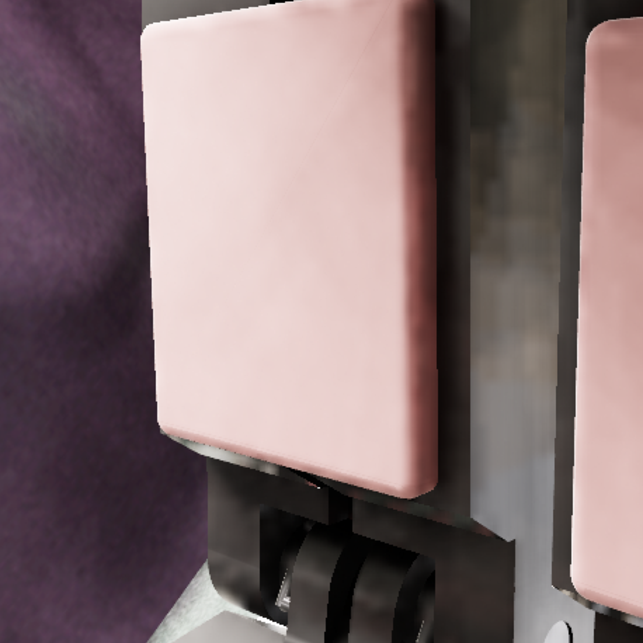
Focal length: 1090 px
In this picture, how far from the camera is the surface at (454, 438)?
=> about 6.4 cm
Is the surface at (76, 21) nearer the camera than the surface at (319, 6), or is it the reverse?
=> the surface at (319, 6)
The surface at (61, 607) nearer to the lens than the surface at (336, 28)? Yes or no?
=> no
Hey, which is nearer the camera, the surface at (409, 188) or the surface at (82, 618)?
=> the surface at (409, 188)
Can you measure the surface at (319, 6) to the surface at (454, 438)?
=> about 2.6 cm
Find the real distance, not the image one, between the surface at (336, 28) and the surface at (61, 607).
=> about 161.9 cm
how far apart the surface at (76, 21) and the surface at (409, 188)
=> about 178.5 cm
